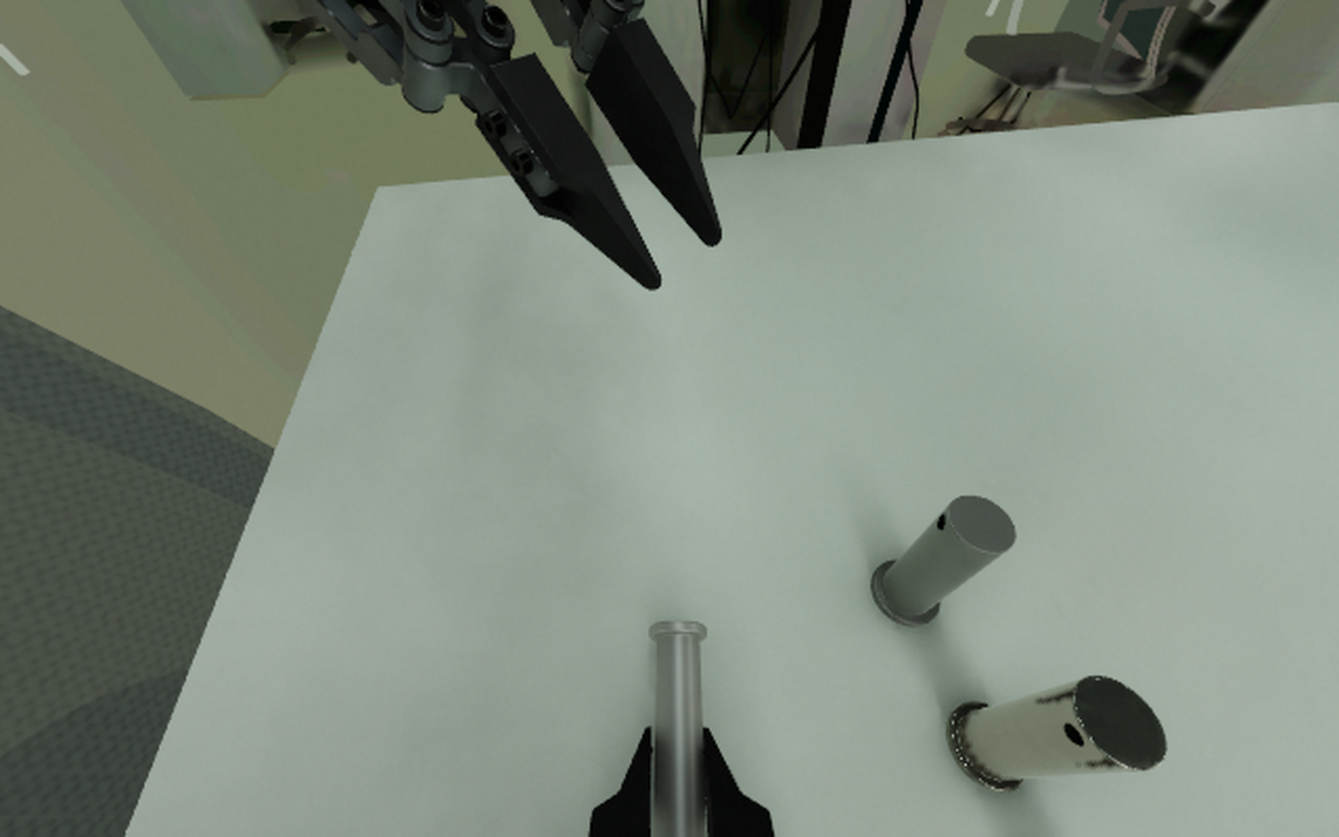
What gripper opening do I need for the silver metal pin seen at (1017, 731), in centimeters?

It measures about 2.3 cm.

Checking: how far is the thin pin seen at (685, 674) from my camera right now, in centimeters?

About 13.8 cm.

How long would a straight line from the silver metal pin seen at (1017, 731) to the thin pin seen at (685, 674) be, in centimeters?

Around 9.5 cm.

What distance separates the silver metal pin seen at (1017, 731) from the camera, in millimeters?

Approximately 136 mm.

